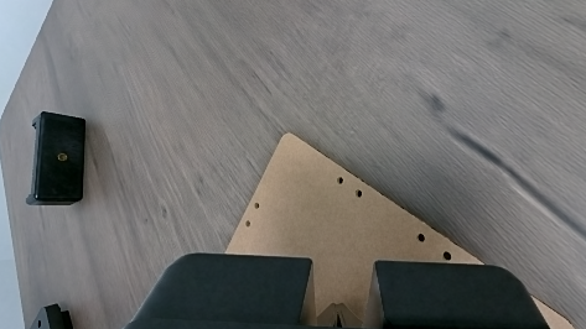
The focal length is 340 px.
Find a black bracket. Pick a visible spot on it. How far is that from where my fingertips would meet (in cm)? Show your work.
Where the fingertips would meet: at (336, 311), depth ≈ 14.8 cm
Black bracket: at (52, 168), depth ≈ 30.1 cm
Forward = object depth - fingertip depth = 30.1 - 14.8 = 15.3 cm
Right of the fingertips ≈ -24.9 cm
Down from the fingertips ≈ -5.1 cm
Total distance = sqrt(forward^2 + right^2 + down^2) = sqrt(15.3^2 + (-24.9)^2 + (-5.1)^2) = 29.7 cm
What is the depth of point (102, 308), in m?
0.269
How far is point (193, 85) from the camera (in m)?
0.247
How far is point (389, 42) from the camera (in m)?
0.164
